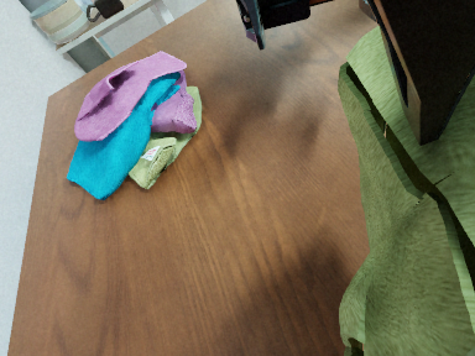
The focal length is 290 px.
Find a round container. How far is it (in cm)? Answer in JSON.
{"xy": [72, 8], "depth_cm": 106.9}
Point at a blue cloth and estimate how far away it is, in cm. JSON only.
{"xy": [93, 160], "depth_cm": 48.3}
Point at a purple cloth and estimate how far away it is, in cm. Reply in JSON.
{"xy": [126, 87], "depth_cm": 47.9}
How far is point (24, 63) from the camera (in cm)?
81.3
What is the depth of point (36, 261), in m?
0.419
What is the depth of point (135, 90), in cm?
46.7
